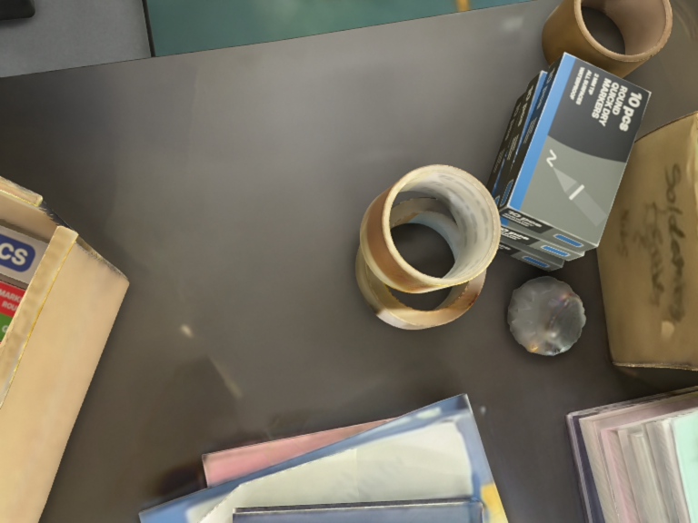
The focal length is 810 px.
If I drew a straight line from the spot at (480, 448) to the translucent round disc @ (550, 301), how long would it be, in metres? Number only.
0.140
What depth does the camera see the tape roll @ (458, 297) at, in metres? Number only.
0.640
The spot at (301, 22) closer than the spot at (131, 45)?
No.
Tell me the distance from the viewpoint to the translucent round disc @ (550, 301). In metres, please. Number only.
0.675
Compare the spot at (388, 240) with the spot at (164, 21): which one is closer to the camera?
spot at (388, 240)
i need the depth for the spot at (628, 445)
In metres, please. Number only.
0.587
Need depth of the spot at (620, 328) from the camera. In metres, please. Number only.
0.678
